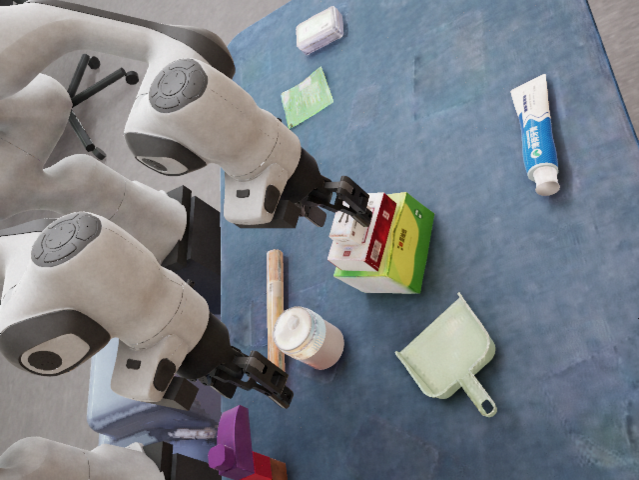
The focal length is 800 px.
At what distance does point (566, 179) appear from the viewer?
1077mm

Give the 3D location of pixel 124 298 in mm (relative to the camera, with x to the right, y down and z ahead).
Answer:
(-186, 56, 759)

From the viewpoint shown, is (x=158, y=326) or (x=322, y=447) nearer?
(x=158, y=326)

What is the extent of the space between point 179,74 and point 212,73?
3.6 cm

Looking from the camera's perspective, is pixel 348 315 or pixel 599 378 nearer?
pixel 599 378

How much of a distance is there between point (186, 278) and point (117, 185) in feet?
0.802

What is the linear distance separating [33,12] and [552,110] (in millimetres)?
703

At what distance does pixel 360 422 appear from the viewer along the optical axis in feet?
3.617

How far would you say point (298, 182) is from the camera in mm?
964

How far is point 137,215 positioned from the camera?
1413 mm

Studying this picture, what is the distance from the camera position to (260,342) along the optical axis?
1.275 meters

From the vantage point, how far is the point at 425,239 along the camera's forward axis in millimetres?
1156

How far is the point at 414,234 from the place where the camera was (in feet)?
3.733

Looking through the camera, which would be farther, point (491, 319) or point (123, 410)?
point (123, 410)

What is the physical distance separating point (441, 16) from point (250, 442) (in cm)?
76.7

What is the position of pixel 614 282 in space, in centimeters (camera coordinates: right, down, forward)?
(36.2, 5.2, 97.7)

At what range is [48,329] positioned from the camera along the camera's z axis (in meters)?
0.756
